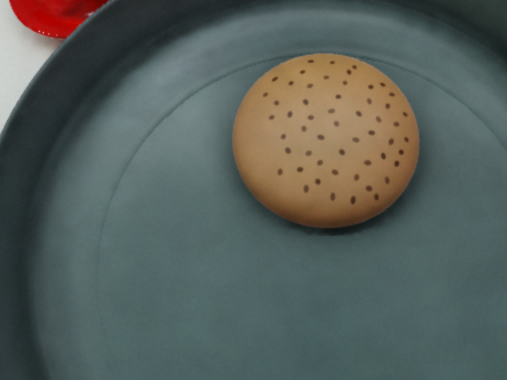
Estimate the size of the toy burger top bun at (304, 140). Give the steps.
Real size ≈ 6.5 cm
Endpoints: (232, 140), (418, 140)
Apparent size = 418 - 232 = 186 px
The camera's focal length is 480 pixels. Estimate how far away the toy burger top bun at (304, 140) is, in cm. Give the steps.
Distance = focal length × real size / apparent size = 480 × 6.5 / 186 = 16.8 cm
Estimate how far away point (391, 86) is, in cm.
16.3
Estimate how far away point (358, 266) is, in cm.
16.8
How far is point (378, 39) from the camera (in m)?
0.180
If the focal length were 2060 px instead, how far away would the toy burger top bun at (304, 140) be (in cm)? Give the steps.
Distance = focal length × real size / apparent size = 2060 × 6.5 / 186 = 72.0 cm
